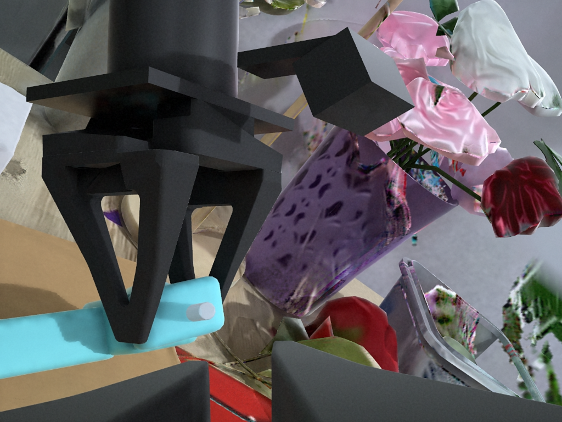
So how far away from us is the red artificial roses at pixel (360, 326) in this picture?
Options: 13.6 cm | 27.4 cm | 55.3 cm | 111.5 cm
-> 55.3 cm
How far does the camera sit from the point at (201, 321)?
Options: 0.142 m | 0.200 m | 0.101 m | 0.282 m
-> 0.282 m
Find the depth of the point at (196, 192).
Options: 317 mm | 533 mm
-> 317 mm
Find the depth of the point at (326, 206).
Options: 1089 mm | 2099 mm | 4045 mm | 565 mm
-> 565 mm
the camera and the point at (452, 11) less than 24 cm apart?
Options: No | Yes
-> No
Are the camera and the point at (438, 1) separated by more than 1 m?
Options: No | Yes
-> No
